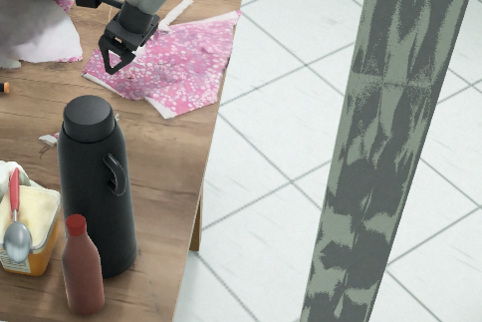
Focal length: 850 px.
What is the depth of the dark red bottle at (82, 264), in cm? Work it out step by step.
Physical size ≈ 5.4 cm
Endpoints: (61, 267), (100, 262)
Size in the image = √((100 − 61)² + (267 − 262)²) = 39 px
Depth = focal length × physical size / size in the image = 850 × 5.4 / 39 = 117.7 cm
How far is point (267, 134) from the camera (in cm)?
265.2
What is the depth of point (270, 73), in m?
2.846
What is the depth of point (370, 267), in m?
0.995
